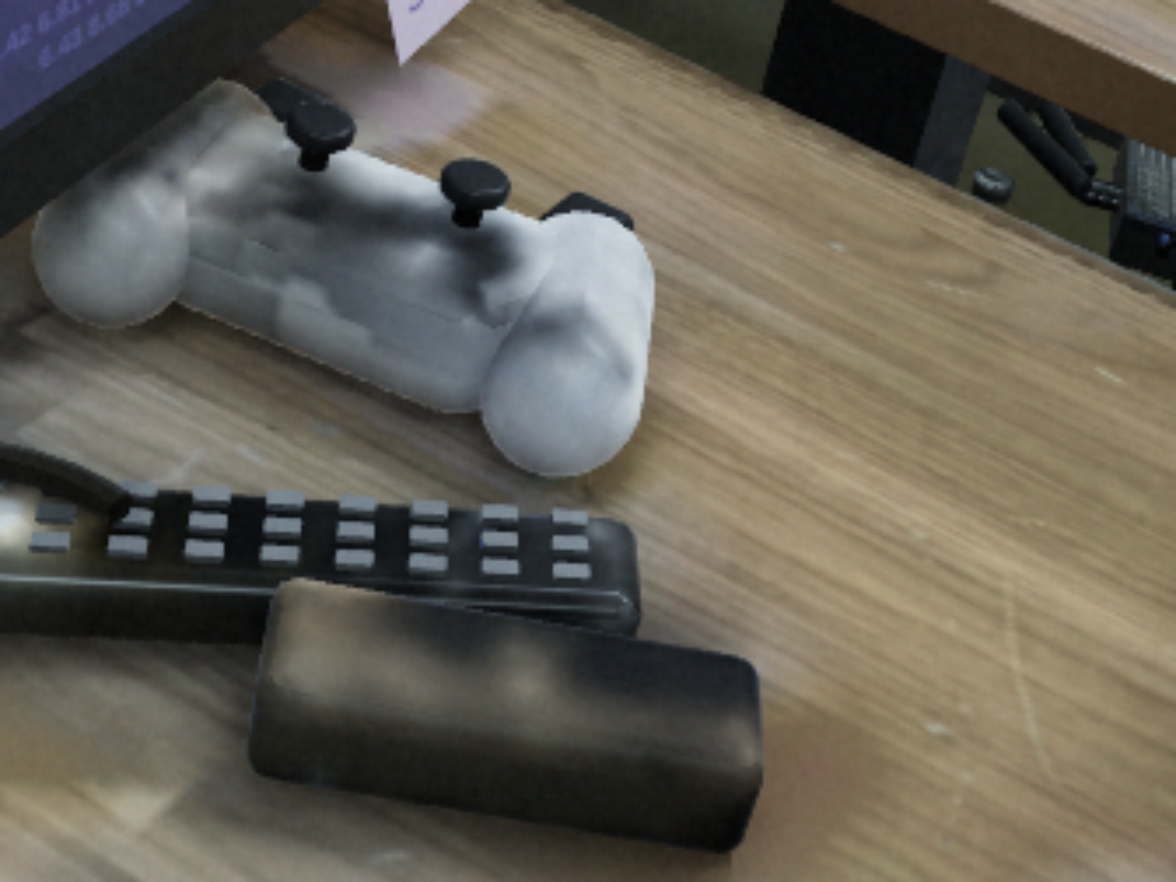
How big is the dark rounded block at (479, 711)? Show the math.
True size ≈ 10.6 cm
Opposite edges: (259, 674), (762, 759)
Size in the image = sqrt((762 - 259)^2 + (759 - 674)^2) = 510 px
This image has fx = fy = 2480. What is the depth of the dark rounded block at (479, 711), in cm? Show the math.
Distance = focal length * true size / size in the image = 2480 * 10.6 / 510 = 51.5 cm
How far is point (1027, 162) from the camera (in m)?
2.46
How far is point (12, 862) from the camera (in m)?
0.49
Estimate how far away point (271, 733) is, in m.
0.51
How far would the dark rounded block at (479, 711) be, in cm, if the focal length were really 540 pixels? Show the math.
Distance = focal length * true size / size in the image = 540 * 10.6 / 510 = 11.2 cm
